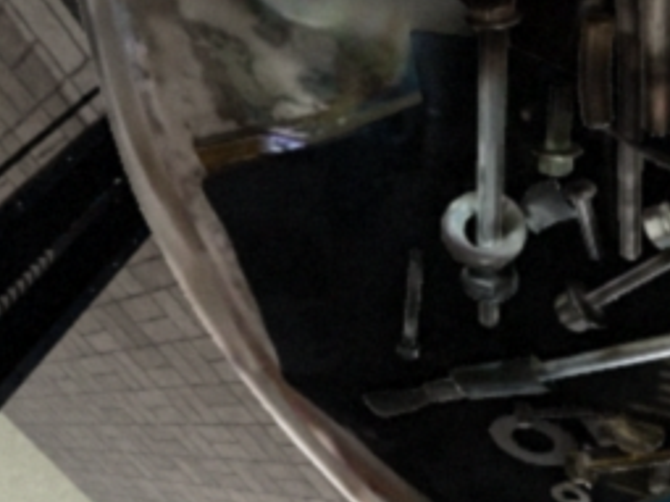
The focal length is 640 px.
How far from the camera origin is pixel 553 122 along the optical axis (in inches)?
6.39

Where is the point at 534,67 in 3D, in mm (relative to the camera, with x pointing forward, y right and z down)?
(162, 44, -44)

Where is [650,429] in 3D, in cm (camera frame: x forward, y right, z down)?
(22.9, 9.4, 5.5)

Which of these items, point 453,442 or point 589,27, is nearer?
point 589,27

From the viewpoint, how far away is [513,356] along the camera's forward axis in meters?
0.233

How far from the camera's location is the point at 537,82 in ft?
0.539

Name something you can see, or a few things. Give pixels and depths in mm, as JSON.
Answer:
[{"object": "long bright bolt", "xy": [660, 227], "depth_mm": 169}]

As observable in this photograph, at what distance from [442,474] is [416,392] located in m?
0.057

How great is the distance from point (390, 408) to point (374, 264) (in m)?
0.073

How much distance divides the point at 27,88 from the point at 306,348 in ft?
5.610

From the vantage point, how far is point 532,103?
0.168 metres

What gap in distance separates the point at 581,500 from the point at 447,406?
5.9 cm

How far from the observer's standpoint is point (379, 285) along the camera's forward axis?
0.231 meters

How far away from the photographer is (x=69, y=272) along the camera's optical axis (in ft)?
2.230

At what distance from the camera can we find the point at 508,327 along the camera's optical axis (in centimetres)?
22.4

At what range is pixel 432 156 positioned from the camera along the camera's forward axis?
0.185m
